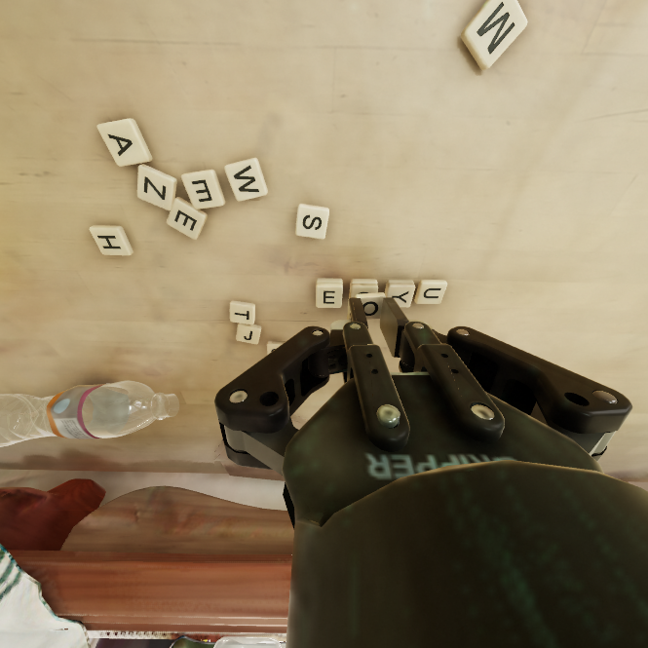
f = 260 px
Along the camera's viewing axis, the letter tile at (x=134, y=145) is 13.0 cm out.
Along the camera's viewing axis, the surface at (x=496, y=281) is 19.1 cm out.
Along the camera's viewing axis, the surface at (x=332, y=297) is 18.8 cm out.
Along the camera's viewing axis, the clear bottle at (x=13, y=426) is 24.3 cm out.
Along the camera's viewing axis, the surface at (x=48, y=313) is 20.8 cm out.
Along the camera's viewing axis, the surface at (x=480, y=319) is 21.4 cm out.
